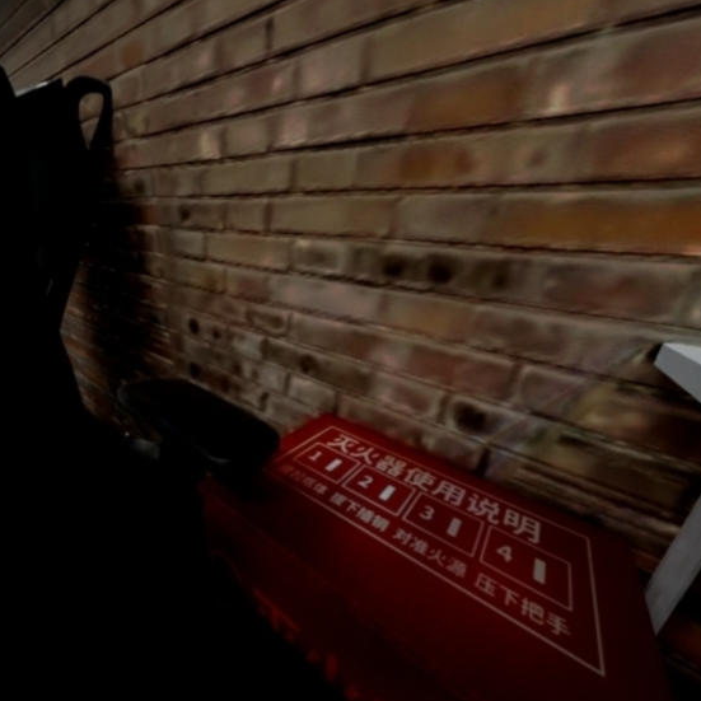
Prompt: Report the point-to-point distance between the spot at x=606, y=683 and the spot at x=552, y=541.
A. 12.2 cm
B. 5.7 cm
Response: A.

Prompt: Report the point-to-point distance between the spot at x=300, y=578 and the spot at x=370, y=503.
A. 6.2 cm
B. 10.2 cm
Response: B.

Prompt: Report the point-to-point distance between the spot at x=546, y=669 and the spot at x=484, y=559.
A. 4.5 cm
B. 30.0 cm
C. 8.4 cm
D. 15.9 cm
Response: C.

Prompt: Next: the spot at x=606, y=683 or the spot at x=552, y=541, which is closer to the camera?
A. the spot at x=606, y=683
B. the spot at x=552, y=541
Response: A.

Prompt: the depth at the spot at x=546, y=669?
A. 18.9 cm
B. 5.2 cm
C. 2.7 cm
D. 9.9 cm
Response: A.

Prompt: The spot at x=370, y=503 — depth?
A. 71.7 cm
B. 32.7 cm
C. 157.3 cm
Response: B.

Prompt: How far is the spot at x=416, y=543 from where the picture was taken?
A. 28.0 cm
B. 45.3 cm
Response: A.

